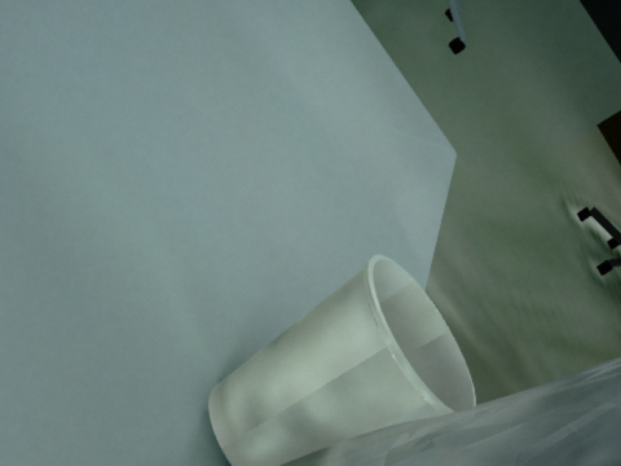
the spot at (434, 315) observed depth ... 551 mm.
the spot at (161, 224) depth (from camera) ... 585 mm.
lens-to-spot at (34, 310) distance ... 469 mm.
larger camera distance the spot at (102, 412) or the spot at (227, 105) ... The spot at (227, 105).
distance camera to the spot at (352, 225) ... 790 mm.
sensor-to-spot at (43, 214) distance ... 508 mm.
